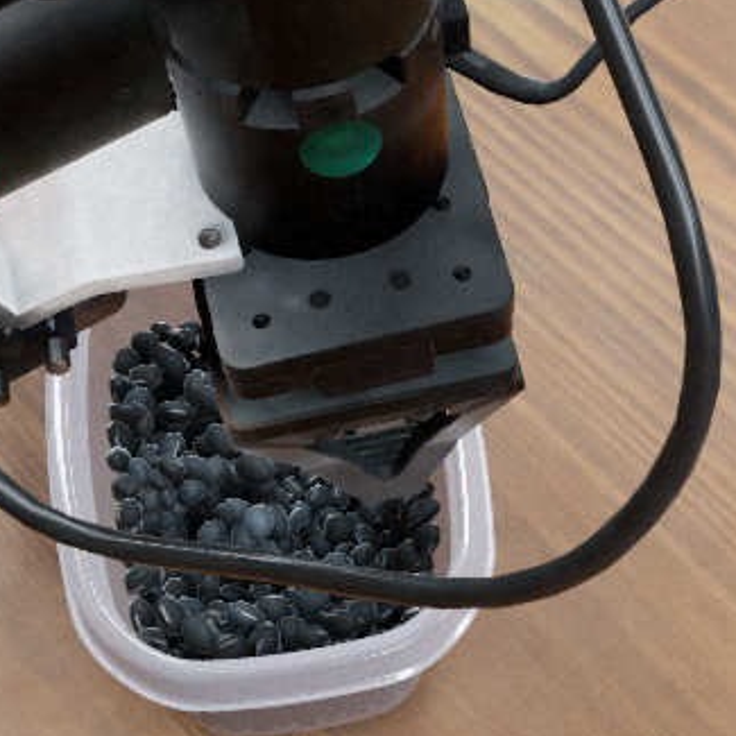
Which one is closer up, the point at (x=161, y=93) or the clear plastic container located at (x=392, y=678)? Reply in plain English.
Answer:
Comparing the point at (x=161, y=93) and the clear plastic container located at (x=392, y=678), the smaller distance from the camera belongs to the point at (x=161, y=93).
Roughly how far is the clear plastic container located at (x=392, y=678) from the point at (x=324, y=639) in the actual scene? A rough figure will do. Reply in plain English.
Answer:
The estimated distance from the point at (x=324, y=639) to the clear plastic container located at (x=392, y=678) is 0.04 meters.
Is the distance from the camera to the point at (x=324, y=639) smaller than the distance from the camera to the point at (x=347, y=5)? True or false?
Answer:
false
